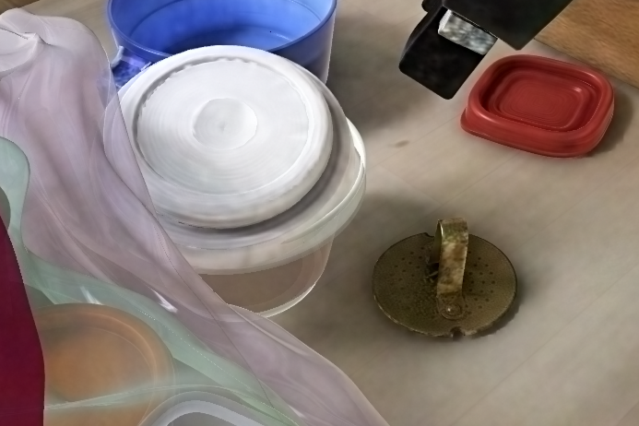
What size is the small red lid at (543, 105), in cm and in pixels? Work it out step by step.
True span ~ 6.8 cm
Edges: (474, 86), (608, 124)
Span in pixels = sqrt((608 - 474)**2 + (124 - 86)**2) = 139 px
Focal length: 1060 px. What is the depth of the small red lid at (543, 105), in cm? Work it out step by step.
Distance from the camera = focal length * true span / span in pixels = 1060 * 6.8 / 139 = 51.9 cm
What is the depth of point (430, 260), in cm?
42.8
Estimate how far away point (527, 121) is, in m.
0.507
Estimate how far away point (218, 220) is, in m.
0.355
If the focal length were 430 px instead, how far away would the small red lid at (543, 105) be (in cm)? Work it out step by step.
Distance from the camera = focal length * true span / span in pixels = 430 * 6.8 / 139 = 21.0 cm
